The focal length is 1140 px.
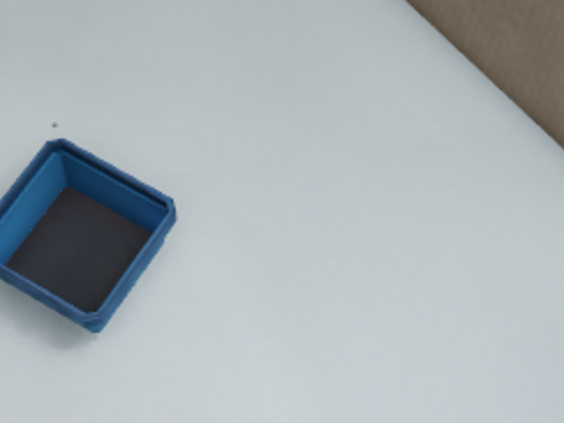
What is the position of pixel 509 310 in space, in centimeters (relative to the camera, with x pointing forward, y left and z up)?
(85.9, -17.3, -7.6)

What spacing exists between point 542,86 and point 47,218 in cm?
40.0

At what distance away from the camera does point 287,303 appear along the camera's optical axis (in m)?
0.85

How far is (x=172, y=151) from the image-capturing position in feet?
2.97

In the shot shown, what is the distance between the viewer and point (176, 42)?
37.44 inches

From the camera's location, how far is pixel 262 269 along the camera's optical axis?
863 millimetres

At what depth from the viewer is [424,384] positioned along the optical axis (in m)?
0.83

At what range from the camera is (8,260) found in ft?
2.79

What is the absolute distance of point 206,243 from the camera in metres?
0.87

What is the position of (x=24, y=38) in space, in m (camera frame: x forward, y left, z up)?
(0.945, 0.213, 0.143)

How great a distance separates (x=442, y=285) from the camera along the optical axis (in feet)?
2.84

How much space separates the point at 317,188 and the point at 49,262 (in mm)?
215

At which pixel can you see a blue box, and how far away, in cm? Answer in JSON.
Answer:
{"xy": [70, 202], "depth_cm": 87.6}
